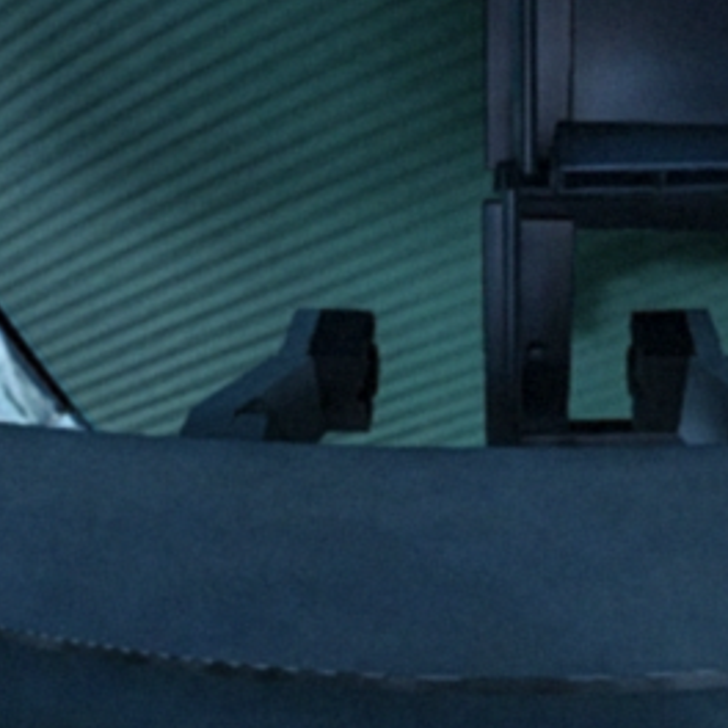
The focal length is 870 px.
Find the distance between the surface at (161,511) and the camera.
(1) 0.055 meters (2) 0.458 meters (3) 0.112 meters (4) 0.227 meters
3
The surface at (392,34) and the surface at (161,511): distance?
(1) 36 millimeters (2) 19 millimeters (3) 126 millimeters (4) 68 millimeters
3
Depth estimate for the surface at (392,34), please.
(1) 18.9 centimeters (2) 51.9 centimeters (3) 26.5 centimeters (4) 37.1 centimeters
1
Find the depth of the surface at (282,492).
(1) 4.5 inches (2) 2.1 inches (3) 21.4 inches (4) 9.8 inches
1
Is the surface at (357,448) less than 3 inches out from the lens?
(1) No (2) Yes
1
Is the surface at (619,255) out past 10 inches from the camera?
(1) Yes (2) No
2
